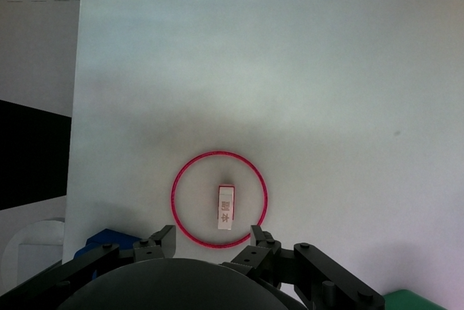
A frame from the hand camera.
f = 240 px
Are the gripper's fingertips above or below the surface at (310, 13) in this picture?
below
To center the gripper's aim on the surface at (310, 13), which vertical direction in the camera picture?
up
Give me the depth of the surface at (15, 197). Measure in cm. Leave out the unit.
32.5
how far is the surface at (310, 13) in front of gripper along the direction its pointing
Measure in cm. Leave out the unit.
10.5
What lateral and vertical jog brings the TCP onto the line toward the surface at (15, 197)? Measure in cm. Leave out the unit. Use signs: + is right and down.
[-28.2, -0.7]
